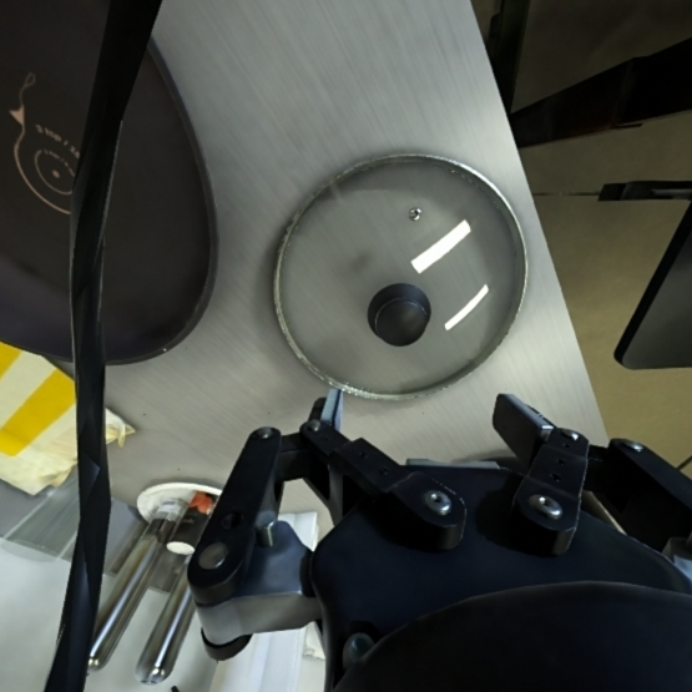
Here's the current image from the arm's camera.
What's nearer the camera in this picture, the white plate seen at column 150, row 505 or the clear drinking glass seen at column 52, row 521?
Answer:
Of the two, the white plate seen at column 150, row 505 and the clear drinking glass seen at column 52, row 521, the one nearest the camera is the clear drinking glass.
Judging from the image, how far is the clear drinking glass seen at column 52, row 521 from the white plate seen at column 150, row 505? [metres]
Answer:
The distance of the clear drinking glass seen at column 52, row 521 from the white plate seen at column 150, row 505 is about 0.13 metres.
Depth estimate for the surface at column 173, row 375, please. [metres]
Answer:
The surface at column 173, row 375 appears at a camera distance of 0.36 metres.
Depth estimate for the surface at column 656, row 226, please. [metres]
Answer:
From where the picture was taken, the surface at column 656, row 226 is about 1.04 metres away.
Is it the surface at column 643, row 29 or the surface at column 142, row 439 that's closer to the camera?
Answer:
When the surface at column 643, row 29 and the surface at column 142, row 439 are compared by distance to the camera, the closer is the surface at column 142, row 439.
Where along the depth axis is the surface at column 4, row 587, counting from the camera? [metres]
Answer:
The scene depth at the surface at column 4, row 587 is 0.38 metres.
